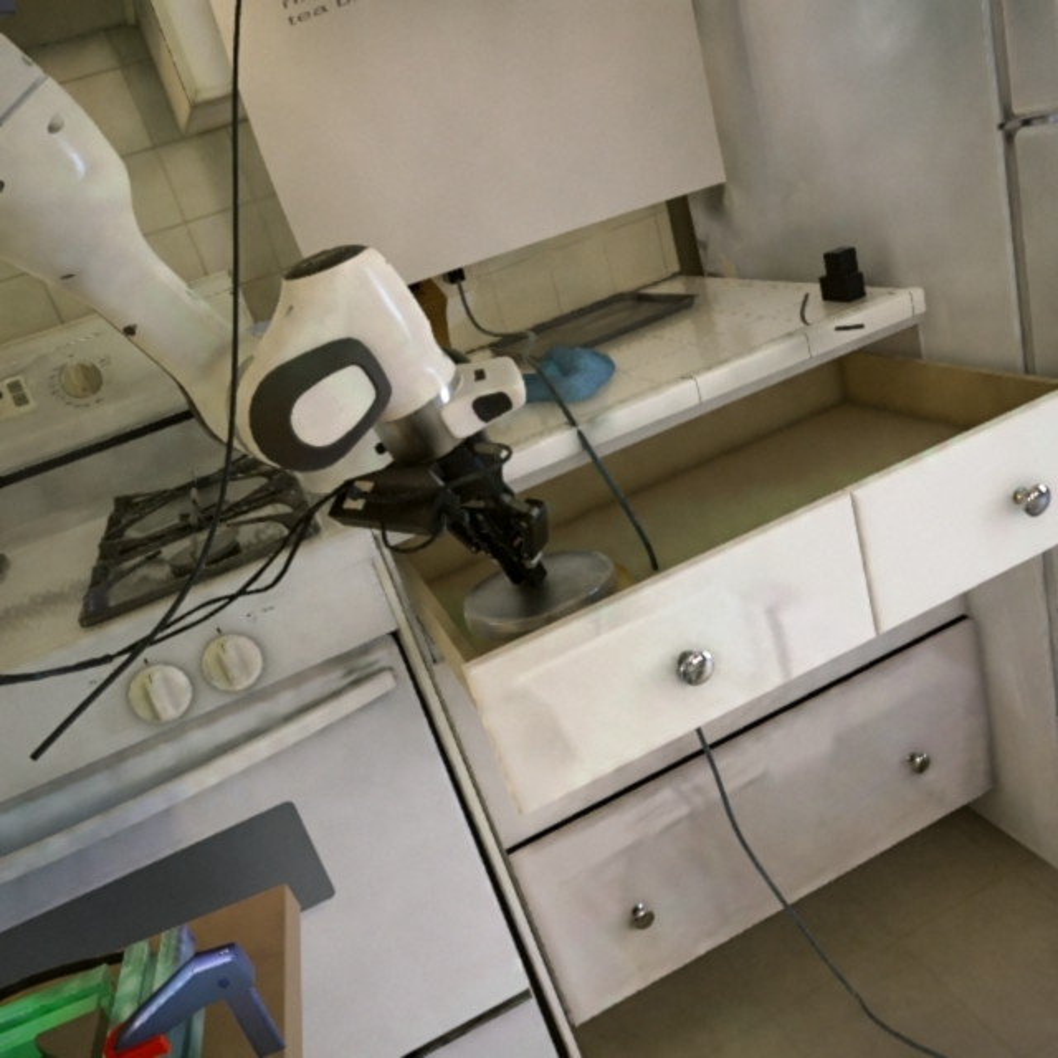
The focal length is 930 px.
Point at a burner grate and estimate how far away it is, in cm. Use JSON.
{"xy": [98, 609], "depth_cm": 96.6}
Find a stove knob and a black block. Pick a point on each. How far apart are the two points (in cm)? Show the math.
Stove knob: at (171, 686), depth: about 91.9 cm
Black block: at (840, 260), depth: about 119.4 cm
Gap in the image plane: about 90.5 cm
Depth gap = 119.4 - 91.9 = 27.5 cm
Straight-line distance = sqrt(gap in the image plane^2 + depth gap^2) = sqrt(90.5^2 + 27.5^2) = 94.6 cm
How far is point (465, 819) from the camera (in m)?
1.092
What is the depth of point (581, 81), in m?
1.238
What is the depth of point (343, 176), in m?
1.149
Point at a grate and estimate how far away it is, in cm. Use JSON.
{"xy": [119, 521], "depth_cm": 125.8}
